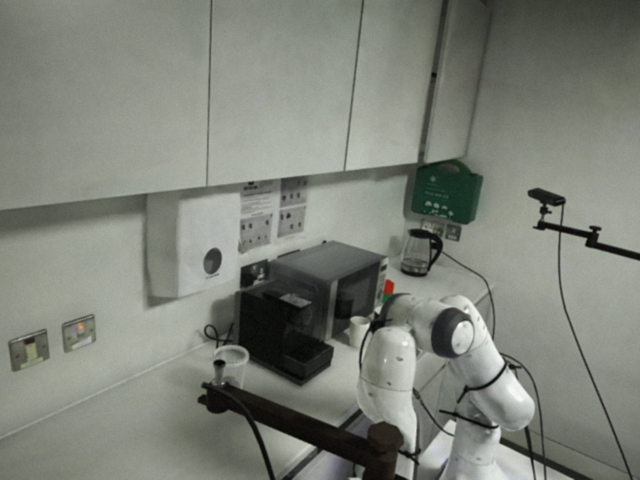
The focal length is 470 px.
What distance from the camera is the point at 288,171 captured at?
1344 mm

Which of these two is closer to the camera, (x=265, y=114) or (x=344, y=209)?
(x=265, y=114)

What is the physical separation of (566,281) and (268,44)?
1.942 meters

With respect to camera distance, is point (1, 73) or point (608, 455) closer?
point (1, 73)

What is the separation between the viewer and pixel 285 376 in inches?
58.73

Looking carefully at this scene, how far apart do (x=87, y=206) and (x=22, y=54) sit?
1.657ft

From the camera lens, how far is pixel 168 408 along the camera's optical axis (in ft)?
4.291

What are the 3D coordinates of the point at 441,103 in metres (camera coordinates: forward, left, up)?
(2.022, -0.522, 0.586)

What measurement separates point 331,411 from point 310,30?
107.3cm

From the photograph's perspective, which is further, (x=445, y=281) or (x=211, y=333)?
(x=445, y=281)

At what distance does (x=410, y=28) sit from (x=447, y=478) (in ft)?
4.845

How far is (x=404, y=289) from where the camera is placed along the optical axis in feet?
7.658

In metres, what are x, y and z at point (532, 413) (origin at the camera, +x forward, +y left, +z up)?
(1.083, -0.489, -0.400)

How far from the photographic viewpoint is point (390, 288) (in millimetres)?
2121

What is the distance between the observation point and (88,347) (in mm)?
1282

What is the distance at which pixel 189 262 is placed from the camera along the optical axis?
4.348 feet

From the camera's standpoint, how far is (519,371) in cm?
258.0
